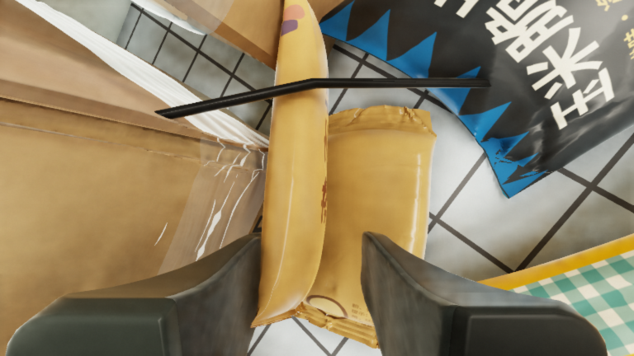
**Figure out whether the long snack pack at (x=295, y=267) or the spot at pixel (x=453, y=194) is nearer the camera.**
long snack pack at (x=295, y=267)

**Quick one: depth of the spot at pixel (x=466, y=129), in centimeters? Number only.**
14.6

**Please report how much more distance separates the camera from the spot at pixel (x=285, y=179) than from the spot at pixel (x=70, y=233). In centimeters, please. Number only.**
2.7

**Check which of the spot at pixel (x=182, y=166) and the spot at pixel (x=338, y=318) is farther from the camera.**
spot at pixel (x=338, y=318)

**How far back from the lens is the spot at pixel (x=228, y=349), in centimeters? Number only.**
7.1

